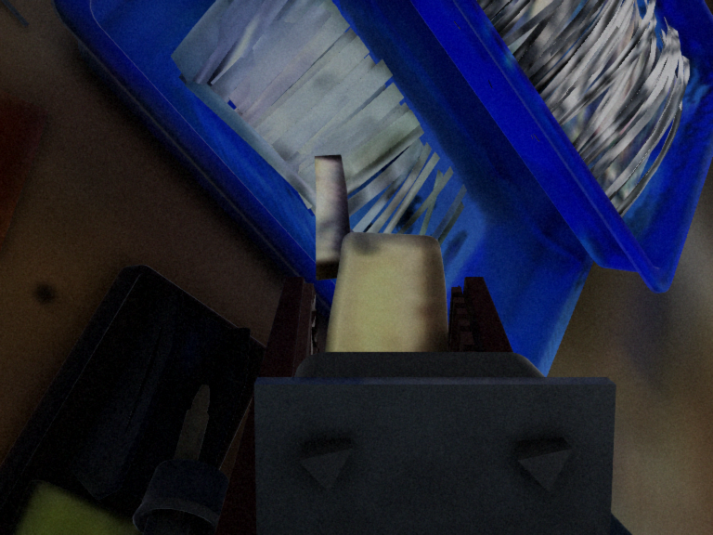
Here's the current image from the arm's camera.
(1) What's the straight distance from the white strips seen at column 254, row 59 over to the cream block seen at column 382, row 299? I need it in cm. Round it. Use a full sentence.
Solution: In the real scene, the white strips seen at column 254, row 59 and the cream block seen at column 382, row 299 are separated by 20 centimetres, point to point.
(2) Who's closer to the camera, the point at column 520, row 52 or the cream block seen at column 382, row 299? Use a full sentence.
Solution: Weighing the point at column 520, row 52 against the cream block seen at column 382, row 299 for camera distance, the nearer is the cream block seen at column 382, row 299.
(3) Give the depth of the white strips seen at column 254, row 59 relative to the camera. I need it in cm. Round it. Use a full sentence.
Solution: The camera's distance to the white strips seen at column 254, row 59 comes out to 34 centimetres.
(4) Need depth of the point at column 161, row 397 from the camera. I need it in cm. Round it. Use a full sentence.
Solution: In this image, the depth of the point at column 161, row 397 is roughly 26 centimetres.
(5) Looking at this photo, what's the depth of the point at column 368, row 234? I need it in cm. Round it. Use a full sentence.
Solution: The distance from the camera to the point at column 368, row 234 is 20 centimetres.
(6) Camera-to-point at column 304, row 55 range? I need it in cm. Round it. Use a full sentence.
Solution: The range from the camera to the point at column 304, row 55 is 35 centimetres.
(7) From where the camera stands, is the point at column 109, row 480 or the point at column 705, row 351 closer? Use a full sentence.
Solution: Weighing the point at column 109, row 480 against the point at column 705, row 351 for camera distance, the nearer is the point at column 109, row 480.
